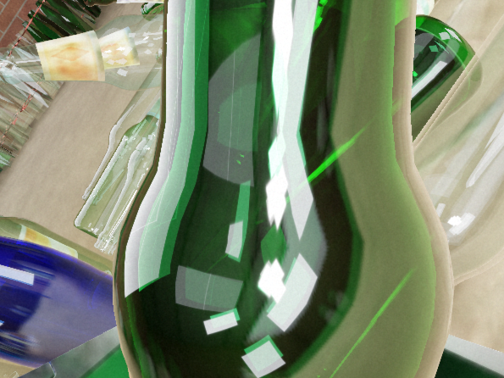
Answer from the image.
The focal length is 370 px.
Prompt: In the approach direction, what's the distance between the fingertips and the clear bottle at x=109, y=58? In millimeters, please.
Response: 249 mm

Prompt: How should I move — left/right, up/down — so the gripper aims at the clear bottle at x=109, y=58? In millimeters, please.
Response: 103 mm to the left, 129 mm up

